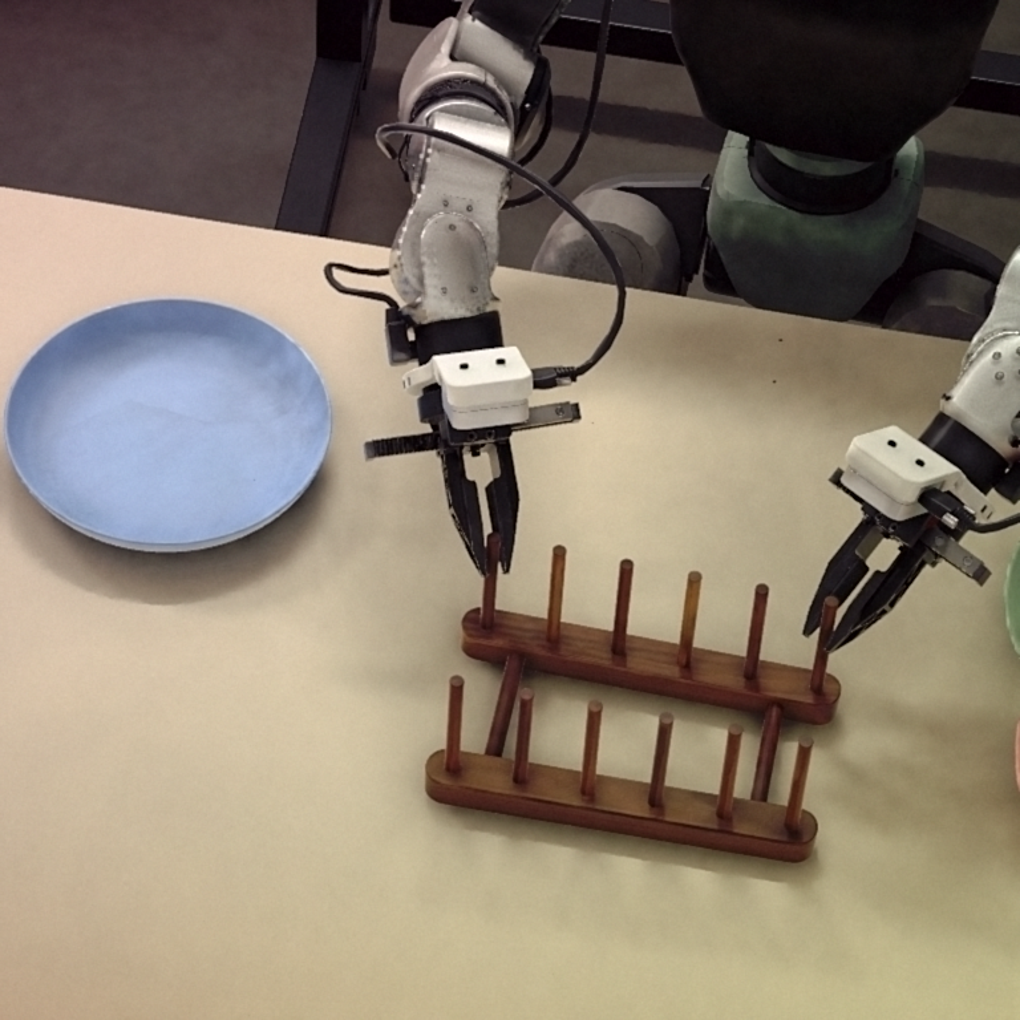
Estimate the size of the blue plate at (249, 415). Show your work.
Actual size ≈ 19.1 cm
Edges: (4, 424), (331, 424)
Size in pixels = 331 - 4 = 327 px
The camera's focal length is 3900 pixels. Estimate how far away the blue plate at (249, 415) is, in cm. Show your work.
Depth = focal length * actual size / size in pixels = 3900 * 19.1 / 327 = 227.8 cm
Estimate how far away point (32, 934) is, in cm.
207.5
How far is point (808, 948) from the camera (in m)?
2.091
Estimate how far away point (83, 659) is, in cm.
219.3
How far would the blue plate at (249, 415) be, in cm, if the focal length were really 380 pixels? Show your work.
Depth = focal length * actual size / size in pixels = 380 * 19.1 / 327 = 22.2 cm
